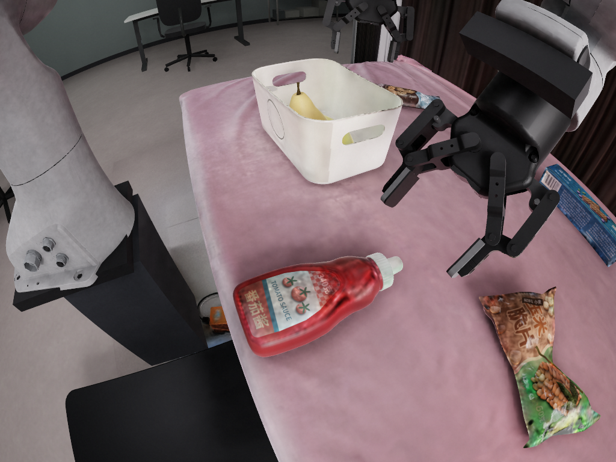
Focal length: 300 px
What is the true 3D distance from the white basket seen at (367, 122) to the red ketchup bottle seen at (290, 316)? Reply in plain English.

Roughly 25.4 centimetres in a straight line.

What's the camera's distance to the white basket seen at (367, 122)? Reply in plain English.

Its depth is about 36.0 centimetres.

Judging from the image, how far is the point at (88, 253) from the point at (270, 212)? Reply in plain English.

Around 24.0 centimetres, point to point.

